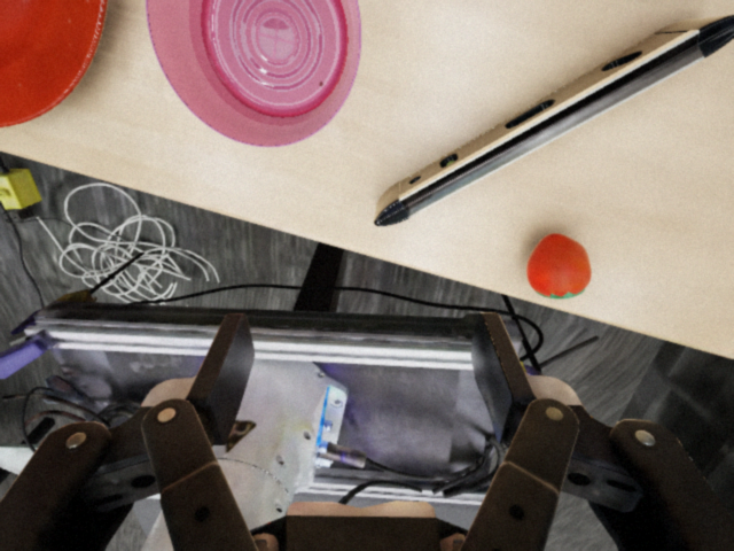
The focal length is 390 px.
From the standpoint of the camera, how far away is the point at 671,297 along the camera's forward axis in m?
0.325

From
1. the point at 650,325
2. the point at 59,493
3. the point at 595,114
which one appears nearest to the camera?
the point at 59,493

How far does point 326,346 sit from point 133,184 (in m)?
0.235

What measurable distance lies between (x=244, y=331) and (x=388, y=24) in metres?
0.218

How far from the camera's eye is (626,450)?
0.086m

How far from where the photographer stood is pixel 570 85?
245 mm

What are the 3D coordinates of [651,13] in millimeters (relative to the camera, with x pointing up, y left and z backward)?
(158, -171, -231)

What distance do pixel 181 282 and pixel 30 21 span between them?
4.461 ft

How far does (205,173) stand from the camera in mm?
301

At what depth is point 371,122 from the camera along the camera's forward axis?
0.898ft

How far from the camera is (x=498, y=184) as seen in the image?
28.9 cm

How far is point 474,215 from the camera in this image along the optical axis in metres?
0.302

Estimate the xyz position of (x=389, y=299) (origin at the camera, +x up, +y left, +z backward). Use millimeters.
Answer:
(-91, -87, -1490)

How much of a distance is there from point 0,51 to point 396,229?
0.988 ft

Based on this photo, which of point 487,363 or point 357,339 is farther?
point 357,339

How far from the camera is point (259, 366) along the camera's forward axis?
438 millimetres

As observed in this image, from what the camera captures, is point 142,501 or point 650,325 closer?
point 650,325
